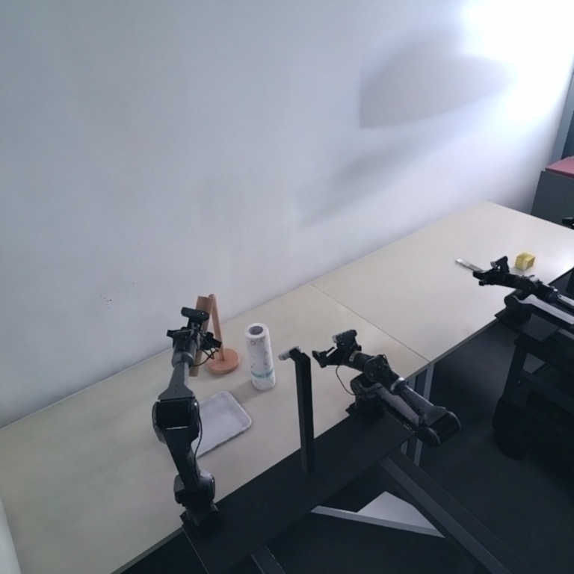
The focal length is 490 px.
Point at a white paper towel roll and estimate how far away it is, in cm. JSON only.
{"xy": [262, 351], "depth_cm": 165.4}
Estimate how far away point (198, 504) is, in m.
1.25
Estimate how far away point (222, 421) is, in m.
1.65
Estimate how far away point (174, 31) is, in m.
1.46
